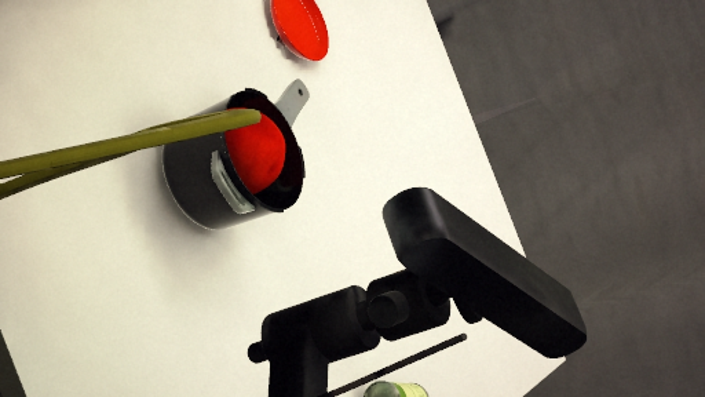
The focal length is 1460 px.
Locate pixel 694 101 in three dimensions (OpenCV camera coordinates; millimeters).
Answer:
(534, -152, 2274)

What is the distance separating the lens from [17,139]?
1.171m

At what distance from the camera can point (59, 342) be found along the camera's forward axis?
3.737 ft

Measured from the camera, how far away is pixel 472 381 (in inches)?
65.47

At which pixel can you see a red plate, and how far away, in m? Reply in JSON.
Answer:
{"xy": [300, 39], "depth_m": 1.579}

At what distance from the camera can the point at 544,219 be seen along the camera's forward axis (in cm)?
245.7

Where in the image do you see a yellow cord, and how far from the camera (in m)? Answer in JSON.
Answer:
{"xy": [181, 130], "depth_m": 0.490}

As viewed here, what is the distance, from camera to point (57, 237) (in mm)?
1174

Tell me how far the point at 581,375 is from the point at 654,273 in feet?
0.785

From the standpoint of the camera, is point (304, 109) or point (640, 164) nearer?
point (304, 109)

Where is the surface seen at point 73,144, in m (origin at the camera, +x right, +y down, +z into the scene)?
(-0.235, -0.046, 1.226)

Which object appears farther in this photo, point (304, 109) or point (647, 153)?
point (647, 153)

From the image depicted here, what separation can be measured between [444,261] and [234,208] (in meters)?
0.559

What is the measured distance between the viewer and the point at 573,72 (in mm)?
2342

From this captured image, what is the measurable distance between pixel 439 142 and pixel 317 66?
247 mm

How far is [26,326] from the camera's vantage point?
43.91 inches

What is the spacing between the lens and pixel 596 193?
2400 millimetres

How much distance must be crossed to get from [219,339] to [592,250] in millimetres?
1248

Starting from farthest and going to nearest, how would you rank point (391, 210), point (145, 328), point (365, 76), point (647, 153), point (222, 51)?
point (647, 153) → point (365, 76) → point (222, 51) → point (145, 328) → point (391, 210)
